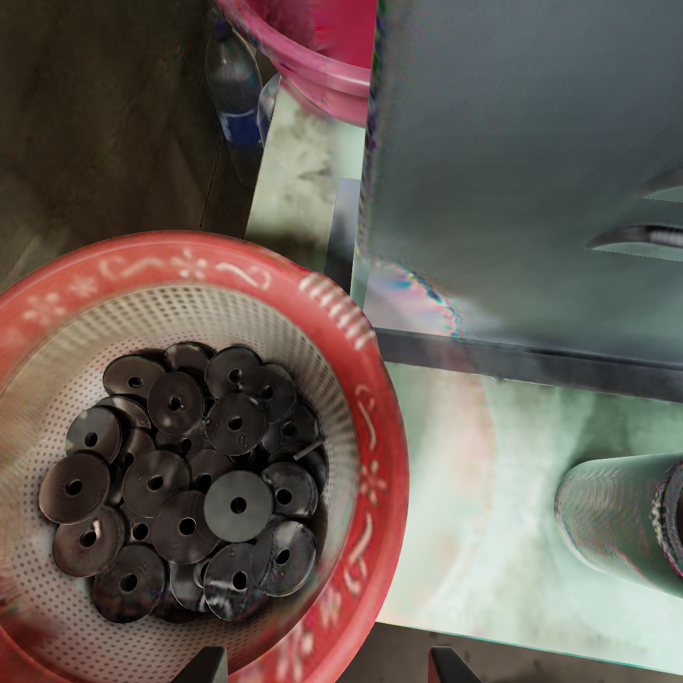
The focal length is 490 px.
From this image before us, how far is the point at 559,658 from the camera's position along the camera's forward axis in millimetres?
916

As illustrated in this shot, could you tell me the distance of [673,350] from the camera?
25.3cm

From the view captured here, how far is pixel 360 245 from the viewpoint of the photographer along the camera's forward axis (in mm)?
195

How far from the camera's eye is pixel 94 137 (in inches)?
19.70

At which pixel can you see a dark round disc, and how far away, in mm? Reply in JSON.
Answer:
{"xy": [246, 409], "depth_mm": 246}

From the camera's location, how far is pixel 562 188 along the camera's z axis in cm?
14.4

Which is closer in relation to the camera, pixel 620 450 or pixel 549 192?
pixel 549 192

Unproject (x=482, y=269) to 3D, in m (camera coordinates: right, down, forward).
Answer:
(0.056, -0.029, 0.197)

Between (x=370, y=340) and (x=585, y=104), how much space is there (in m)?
0.102

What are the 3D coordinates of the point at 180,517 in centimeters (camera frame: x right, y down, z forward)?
(-7.2, 7.8, 22.1)

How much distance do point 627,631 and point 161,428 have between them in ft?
0.800

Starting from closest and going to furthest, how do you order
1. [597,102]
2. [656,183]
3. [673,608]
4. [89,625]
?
[597,102], [656,183], [89,625], [673,608]

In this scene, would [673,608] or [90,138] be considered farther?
[90,138]

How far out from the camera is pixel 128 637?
20.7 centimetres

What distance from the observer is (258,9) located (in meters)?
0.323

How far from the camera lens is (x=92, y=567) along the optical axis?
0.710 ft

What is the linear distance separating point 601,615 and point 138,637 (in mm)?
212

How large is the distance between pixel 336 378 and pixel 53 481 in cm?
13.8
